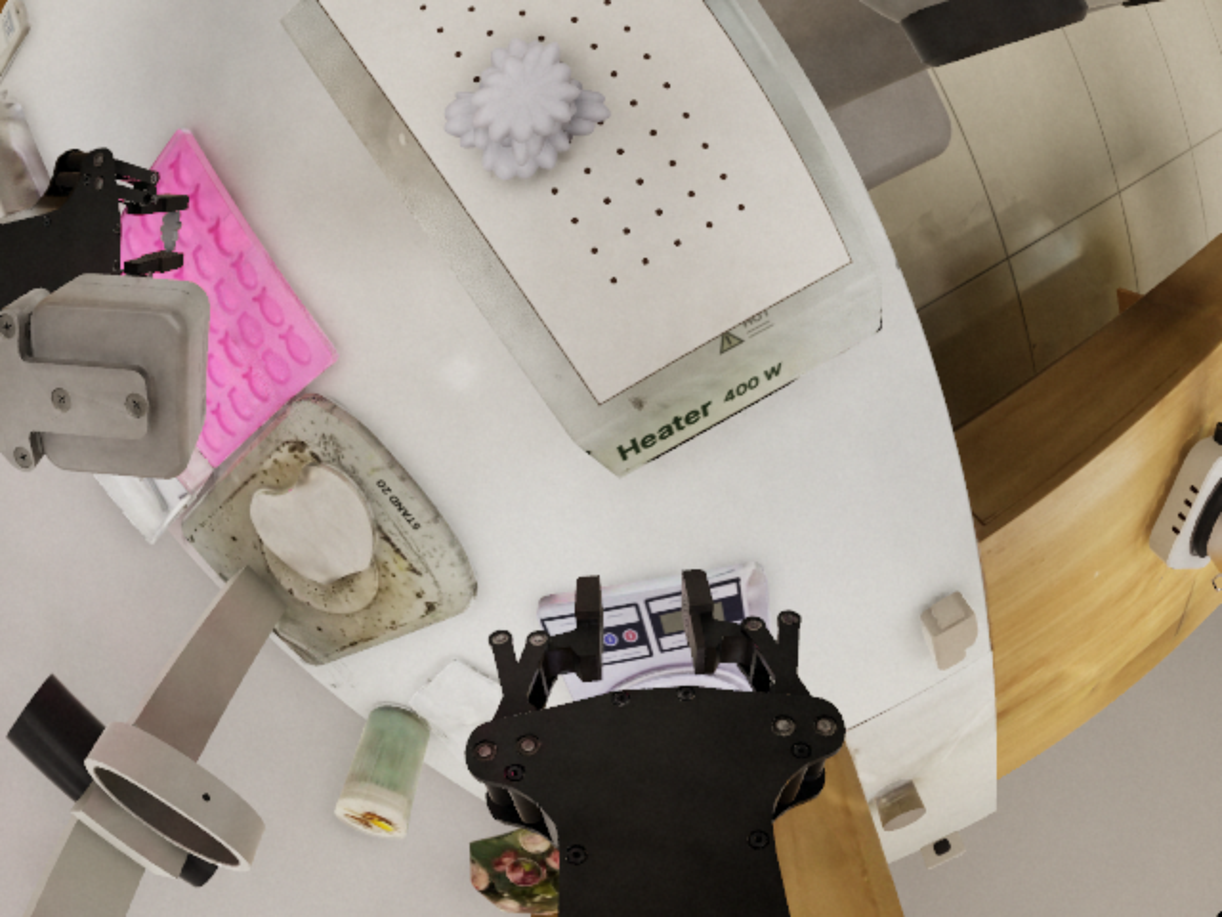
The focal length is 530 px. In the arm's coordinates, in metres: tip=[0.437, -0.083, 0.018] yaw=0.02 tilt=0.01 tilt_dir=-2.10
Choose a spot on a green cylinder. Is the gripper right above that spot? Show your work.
Green cylinder: pixel (384, 768)
Spot straight below the gripper: (629, 470)
Gap right in the picture ≈ -0.226 m
Gap up in the picture ≈ -0.282 m
Picture right, in the arm's axes = (cos(yaw), sin(yaw)) = (cos(0.02), sin(0.02)) = (1.000, 0.020)
Picture up, in the arm's axes = (-sin(yaw), cos(yaw)) = (-0.020, 1.000)
Move = gap right × picture right + gap up × picture up = -0.226 × (1.000, 0.020) + (-0.282) × (-0.020, 1.000) = (-0.220, -0.287) m
New position = tip + move = (0.437, -0.083) + (-0.220, -0.287) = (0.217, -0.370) m
Length of the move = √((-0.220)² + (-0.287)²) = 0.362 m
Lined up (within 0.02 m)? 0.362 ≥ 0.02, so no
